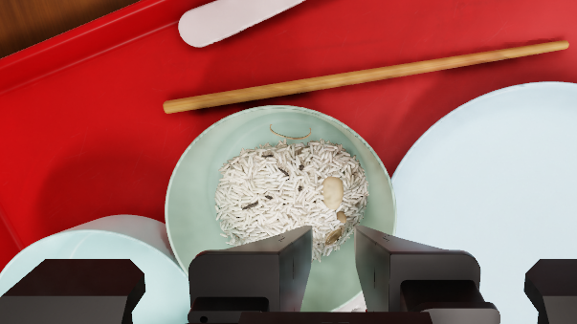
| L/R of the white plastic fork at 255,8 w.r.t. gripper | Left |
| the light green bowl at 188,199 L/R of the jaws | Left |
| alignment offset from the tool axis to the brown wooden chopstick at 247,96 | Left 2.0 inches; up 2.2 inches |
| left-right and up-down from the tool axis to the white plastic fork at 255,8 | Left 1.7 inches; up 4.2 inches |
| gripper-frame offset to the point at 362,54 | Right 0.7 inches; up 3.2 inches; forward 2.5 inches |
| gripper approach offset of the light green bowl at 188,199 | 1.3 inches |
